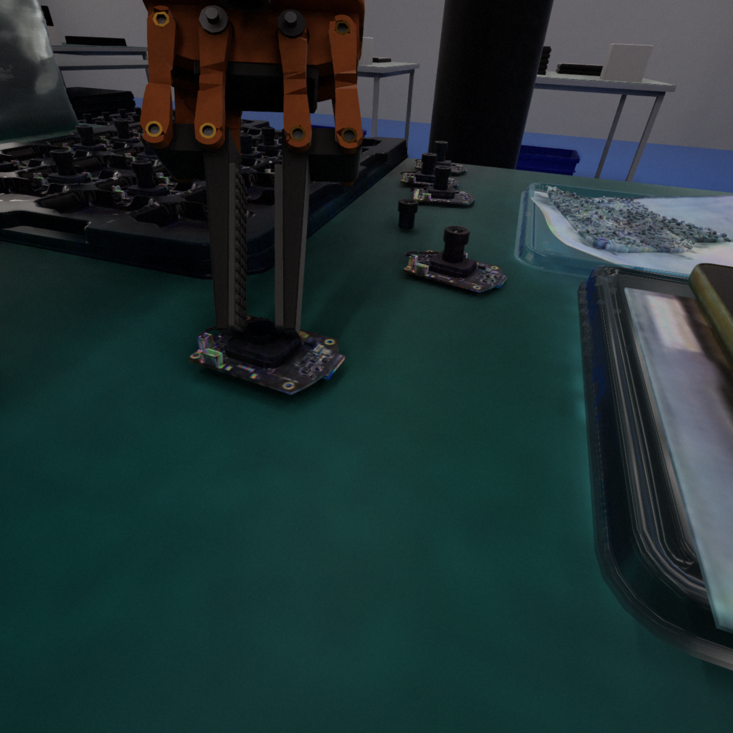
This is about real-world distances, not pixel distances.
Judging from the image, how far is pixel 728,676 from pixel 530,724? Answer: 49 mm
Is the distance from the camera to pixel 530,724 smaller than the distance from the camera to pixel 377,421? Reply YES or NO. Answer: YES
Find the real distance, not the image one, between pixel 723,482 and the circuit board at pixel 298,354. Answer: 145 mm
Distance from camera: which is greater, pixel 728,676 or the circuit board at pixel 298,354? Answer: the circuit board at pixel 298,354
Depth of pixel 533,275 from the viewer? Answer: 271 mm
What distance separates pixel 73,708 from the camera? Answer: 89 mm
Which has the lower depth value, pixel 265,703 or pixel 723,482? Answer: pixel 265,703
